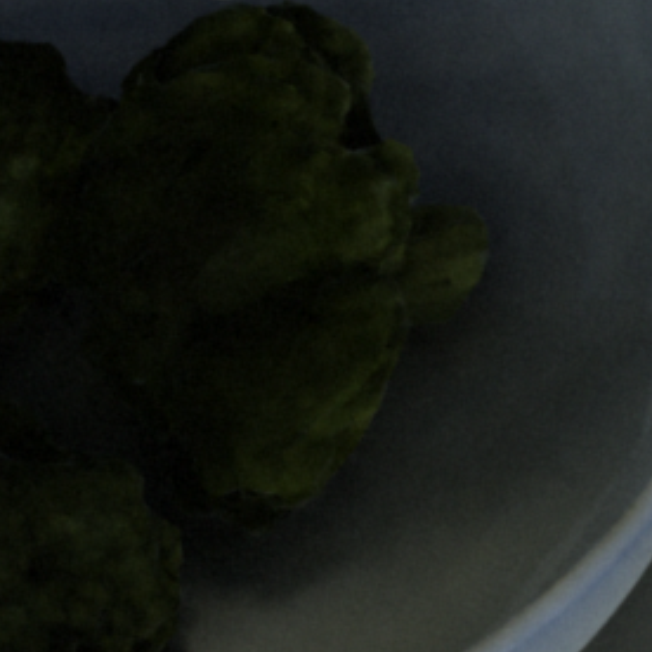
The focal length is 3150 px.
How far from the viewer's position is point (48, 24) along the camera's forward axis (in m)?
0.429

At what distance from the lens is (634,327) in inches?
14.85

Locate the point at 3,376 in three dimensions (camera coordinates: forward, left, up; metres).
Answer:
(0.399, 0.041, -0.006)

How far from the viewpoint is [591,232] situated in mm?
391

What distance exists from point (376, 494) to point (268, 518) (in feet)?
0.064

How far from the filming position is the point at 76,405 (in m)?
0.395

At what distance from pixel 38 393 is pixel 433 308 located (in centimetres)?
5.1

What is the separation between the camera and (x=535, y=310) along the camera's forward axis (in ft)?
1.283

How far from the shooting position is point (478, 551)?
36.8 centimetres

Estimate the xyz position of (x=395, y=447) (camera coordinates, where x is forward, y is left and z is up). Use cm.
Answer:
(38.6, -0.8, -1.5)

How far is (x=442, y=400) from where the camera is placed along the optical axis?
1.274ft

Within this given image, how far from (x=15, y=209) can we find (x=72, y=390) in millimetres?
30

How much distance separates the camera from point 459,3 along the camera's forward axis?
412mm
